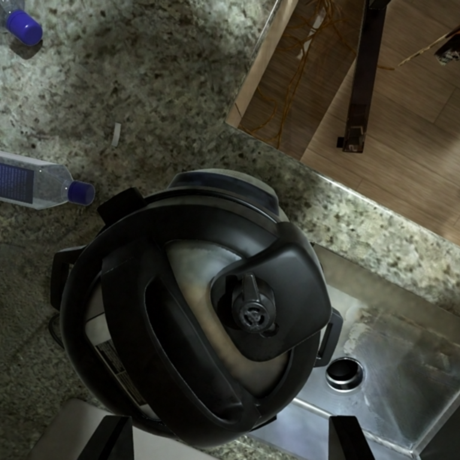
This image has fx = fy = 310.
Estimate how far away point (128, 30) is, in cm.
41.2
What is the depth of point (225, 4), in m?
0.403
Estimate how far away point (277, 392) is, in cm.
26.1
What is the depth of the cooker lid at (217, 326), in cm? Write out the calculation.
Physical span ≈ 21.0 cm
Edges: (69, 274), (314, 361)
Apparent span = √((314 - 69)² + (361 - 274)²) = 260 px
Distance = focal length · physical span / apparent span = 310 · 21.0 / 260 = 25.0 cm
